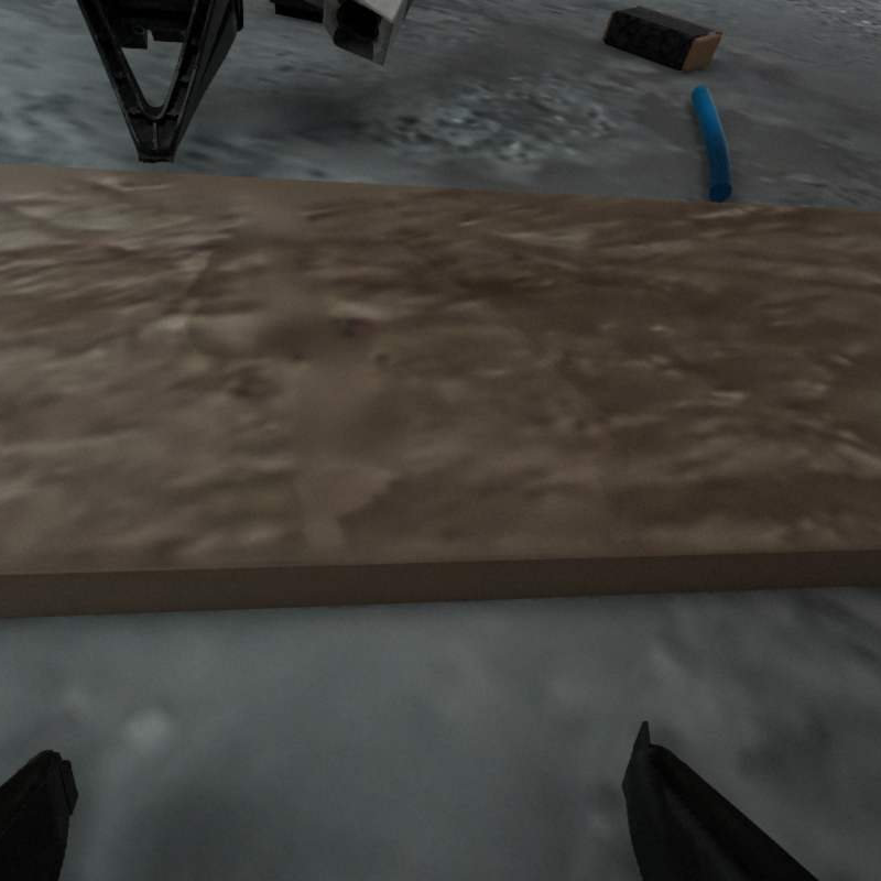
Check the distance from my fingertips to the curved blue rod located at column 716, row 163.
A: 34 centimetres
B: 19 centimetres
A: 34 centimetres
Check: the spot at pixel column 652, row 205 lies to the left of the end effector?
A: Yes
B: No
B: No
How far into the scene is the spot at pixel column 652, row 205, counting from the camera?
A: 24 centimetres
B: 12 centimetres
A: 24 centimetres
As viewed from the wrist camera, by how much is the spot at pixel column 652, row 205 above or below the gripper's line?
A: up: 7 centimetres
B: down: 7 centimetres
A: up: 7 centimetres
